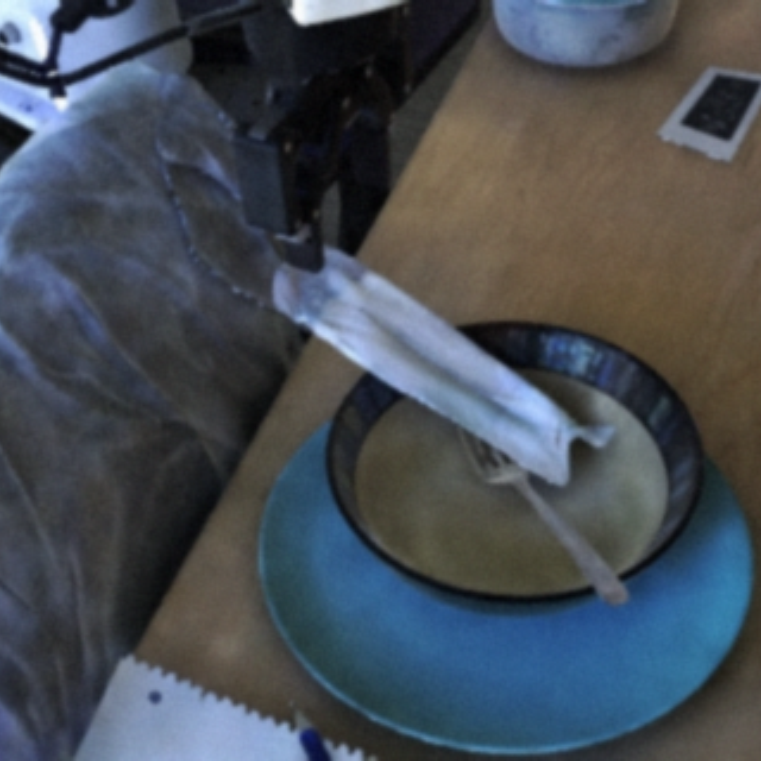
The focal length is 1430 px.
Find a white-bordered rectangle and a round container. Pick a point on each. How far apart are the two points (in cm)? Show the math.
White-bordered rectangle: pixel (702, 129), depth ~ 104.4 cm
Round container: pixel (562, 39), depth ~ 109.2 cm
Gap in the image plane ~ 12.0 cm
Depth gap = 109.2 - 104.4 = 4.8 cm
Total distance = sqrt(gap in the image plane**2 + depth gap**2) = sqrt(12.0**2 + 4.8**2) = 12.9 cm
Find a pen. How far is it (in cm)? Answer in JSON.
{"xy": [315, 743], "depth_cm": 70.5}
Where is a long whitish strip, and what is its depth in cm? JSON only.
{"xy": [505, 412], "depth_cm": 81.8}
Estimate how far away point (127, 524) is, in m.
0.805
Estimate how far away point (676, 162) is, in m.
1.025
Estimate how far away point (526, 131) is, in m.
1.066
